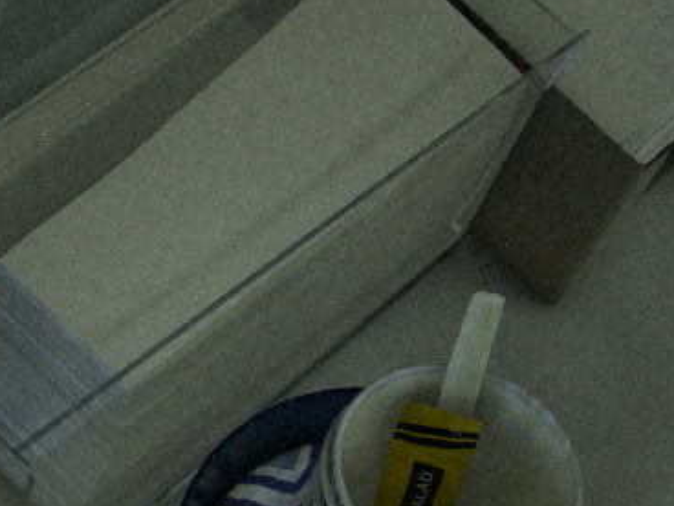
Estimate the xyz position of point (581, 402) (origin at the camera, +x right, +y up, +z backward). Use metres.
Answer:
(0.105, -0.064, -1.133)

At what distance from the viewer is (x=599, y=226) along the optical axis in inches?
43.40

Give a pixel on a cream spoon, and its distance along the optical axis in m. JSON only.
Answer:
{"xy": [462, 382], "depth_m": 0.913}

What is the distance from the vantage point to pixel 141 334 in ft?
3.103

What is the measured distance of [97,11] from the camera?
0.992 m

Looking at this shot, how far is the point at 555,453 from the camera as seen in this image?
36.04 inches

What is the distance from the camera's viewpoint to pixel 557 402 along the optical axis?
3.706 feet

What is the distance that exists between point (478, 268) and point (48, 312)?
270 millimetres

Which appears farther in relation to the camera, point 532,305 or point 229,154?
point 532,305

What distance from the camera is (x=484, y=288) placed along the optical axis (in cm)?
115.0

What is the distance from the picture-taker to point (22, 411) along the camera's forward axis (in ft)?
3.265

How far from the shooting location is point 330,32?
104.4 cm

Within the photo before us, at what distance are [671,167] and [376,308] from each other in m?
0.169

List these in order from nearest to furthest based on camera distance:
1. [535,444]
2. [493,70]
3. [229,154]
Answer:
[535,444] < [229,154] < [493,70]

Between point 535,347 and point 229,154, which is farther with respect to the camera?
point 535,347

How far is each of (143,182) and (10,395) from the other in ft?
0.318

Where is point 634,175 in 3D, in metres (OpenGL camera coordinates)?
(0.121, 0.032, -1.071)

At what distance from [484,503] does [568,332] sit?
0.210 meters

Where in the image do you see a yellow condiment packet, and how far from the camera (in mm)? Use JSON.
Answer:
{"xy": [436, 448], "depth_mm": 913}
